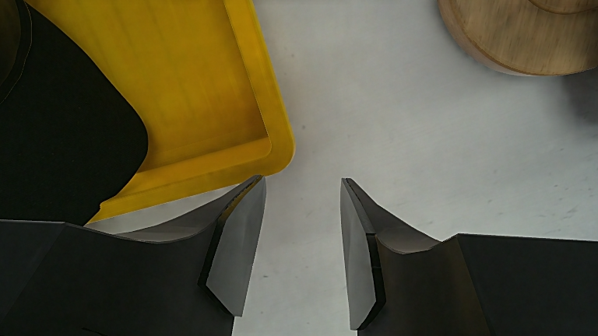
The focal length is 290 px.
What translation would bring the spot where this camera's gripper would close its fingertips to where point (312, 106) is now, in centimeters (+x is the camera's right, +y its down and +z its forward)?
(0.9, -5.1, 8.5)

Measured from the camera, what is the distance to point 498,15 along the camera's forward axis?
0.597 ft

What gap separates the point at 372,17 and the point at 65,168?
8.87 inches

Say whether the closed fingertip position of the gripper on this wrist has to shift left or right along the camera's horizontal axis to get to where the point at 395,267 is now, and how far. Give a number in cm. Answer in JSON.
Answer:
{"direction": "right", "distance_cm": 1.8}

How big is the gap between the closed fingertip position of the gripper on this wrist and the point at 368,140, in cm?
10.9

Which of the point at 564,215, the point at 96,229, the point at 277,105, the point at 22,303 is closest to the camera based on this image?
the point at 22,303

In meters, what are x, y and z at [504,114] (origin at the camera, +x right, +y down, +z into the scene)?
(0.157, -0.041, 0.221)

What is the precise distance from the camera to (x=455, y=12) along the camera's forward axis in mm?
184

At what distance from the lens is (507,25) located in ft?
0.602

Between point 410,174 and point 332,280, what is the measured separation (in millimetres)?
123

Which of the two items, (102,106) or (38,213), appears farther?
(102,106)

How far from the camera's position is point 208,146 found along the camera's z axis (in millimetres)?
237

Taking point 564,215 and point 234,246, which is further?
point 564,215

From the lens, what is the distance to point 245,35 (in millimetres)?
153

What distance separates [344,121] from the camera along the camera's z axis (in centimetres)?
22.9

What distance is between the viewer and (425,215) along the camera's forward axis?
249mm

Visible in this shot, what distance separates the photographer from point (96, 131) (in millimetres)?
195

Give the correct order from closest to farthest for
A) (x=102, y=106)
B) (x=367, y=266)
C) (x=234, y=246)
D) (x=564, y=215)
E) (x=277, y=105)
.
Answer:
(x=367, y=266) < (x=234, y=246) < (x=277, y=105) < (x=102, y=106) < (x=564, y=215)

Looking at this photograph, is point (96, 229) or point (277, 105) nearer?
point (277, 105)

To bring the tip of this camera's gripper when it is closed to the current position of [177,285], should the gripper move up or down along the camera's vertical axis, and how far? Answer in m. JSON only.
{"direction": "down", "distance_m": 0.023}

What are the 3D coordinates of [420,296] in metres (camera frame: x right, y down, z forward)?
(0.019, 0.020, 0.046)

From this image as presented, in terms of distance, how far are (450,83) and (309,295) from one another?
0.222 m

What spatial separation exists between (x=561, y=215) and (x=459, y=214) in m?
0.083

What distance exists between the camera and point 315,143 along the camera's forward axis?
0.772 ft

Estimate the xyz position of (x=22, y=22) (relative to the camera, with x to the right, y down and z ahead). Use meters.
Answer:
(-0.174, -0.092, 0.183)

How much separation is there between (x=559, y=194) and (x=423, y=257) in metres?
0.274

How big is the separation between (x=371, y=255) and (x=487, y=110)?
0.204 metres
